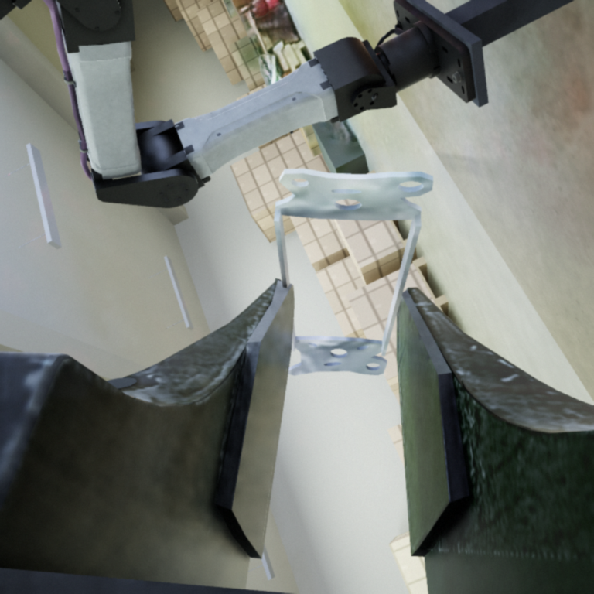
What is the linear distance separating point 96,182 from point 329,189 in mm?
571

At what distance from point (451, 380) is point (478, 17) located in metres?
0.687

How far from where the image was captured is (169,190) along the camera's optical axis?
65.2cm

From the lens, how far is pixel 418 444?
0.349 ft

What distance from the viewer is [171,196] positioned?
0.664m

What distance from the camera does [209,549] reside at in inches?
3.01

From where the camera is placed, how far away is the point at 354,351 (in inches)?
6.87

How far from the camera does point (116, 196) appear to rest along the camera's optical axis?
623mm

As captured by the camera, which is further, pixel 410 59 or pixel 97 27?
pixel 410 59

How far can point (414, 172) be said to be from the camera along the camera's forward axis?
0.310 feet

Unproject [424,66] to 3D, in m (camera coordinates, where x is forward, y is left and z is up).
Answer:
(0.655, -0.158, 0.287)

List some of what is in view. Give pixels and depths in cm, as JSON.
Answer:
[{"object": "metal bracket", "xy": [392, 205], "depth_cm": 10.6}]

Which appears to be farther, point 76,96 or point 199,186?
point 199,186

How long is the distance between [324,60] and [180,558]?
663mm

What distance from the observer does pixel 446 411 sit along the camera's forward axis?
0.082m

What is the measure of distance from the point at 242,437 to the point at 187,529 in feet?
0.069

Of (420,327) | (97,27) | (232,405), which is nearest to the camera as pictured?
(232,405)

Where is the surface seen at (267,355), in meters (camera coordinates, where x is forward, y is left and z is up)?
(0.101, 0.006, -0.011)
